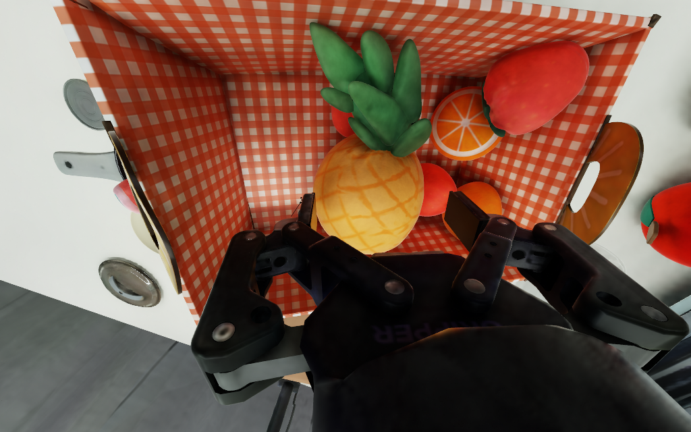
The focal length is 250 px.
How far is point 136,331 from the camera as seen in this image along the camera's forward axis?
1.014 metres

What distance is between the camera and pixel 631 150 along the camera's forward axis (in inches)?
5.22

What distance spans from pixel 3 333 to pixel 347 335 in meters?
1.508

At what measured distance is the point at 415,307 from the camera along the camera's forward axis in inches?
3.10

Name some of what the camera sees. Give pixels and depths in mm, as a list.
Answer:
- toy strawberry (540, 91): 143 mm
- pineapple plush (387, 186): 154 mm

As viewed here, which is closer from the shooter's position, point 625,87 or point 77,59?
point 77,59

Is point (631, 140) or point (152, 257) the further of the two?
point (152, 257)

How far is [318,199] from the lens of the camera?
0.179 metres

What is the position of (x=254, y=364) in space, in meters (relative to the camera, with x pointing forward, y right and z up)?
(0.071, -0.026, -0.042)

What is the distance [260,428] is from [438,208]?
0.991 metres

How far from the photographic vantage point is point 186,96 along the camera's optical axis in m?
0.144

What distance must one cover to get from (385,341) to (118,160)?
0.919ft

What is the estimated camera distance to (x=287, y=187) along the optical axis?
0.737ft

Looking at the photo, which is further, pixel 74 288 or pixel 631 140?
pixel 74 288

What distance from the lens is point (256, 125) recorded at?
7.69 inches

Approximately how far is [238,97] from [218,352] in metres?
0.176

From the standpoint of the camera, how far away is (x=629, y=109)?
22.0 centimetres

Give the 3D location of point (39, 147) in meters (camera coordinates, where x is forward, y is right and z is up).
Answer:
(0.337, -0.410, 0.092)
